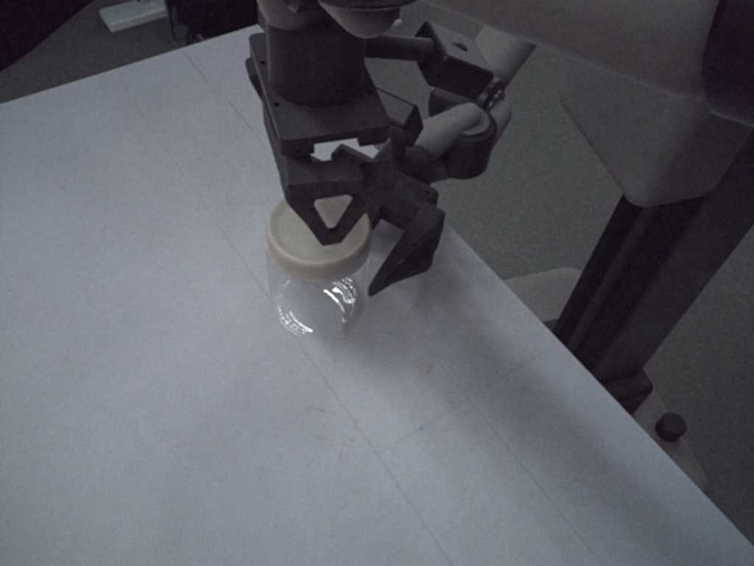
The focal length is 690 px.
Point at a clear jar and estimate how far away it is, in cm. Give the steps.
Pixel: (302, 318)
Opposite edges: (270, 295), (365, 296)
Size in pixels = sqrt((365 - 270)^2 + (296 - 295)^2) = 95 px
Physical size ≈ 7.9 cm
Distance from the camera = focal length * physical size / size in pixels = 690 * 7.9 / 95 = 57.4 cm
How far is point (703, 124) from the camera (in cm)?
53.8
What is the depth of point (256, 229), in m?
0.66
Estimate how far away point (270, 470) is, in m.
0.52
